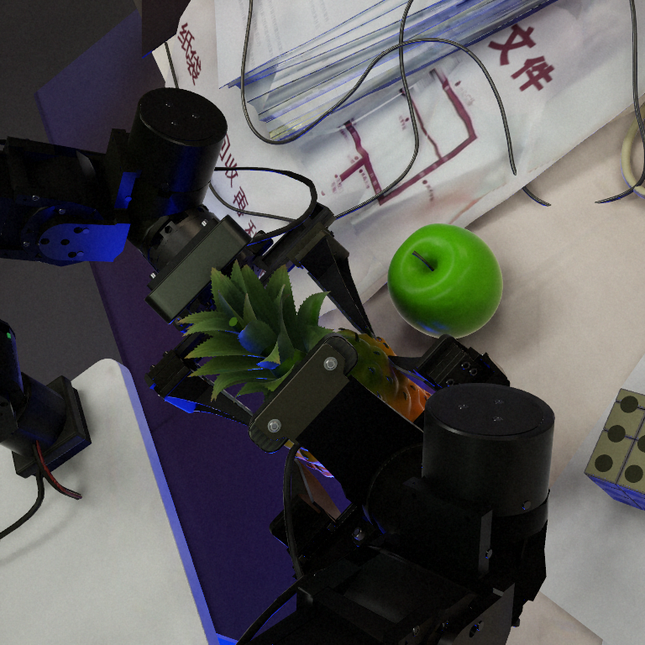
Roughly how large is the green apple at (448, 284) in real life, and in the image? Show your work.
Real span ≈ 8.1 cm
Opposite edges: (404, 241), (486, 322)
Span in the image = √((486 - 404)² + (322 - 241)²) = 115 px
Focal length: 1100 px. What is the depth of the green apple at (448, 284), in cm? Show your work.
Distance = focal length · real span / span in the image = 1100 · 8.1 / 115 = 77.5 cm
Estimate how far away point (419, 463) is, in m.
0.599
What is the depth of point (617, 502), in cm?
69.0
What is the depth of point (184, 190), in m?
0.748
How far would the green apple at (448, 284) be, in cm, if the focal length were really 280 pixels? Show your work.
Distance = focal length · real span / span in the image = 280 · 8.1 / 115 = 19.7 cm
